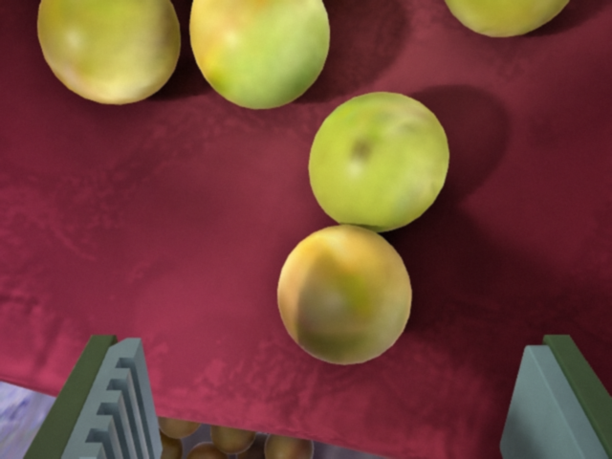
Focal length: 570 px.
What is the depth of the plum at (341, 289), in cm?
12.0
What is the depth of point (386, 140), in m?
0.115
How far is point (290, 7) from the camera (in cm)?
11.9
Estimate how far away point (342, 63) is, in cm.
15.1
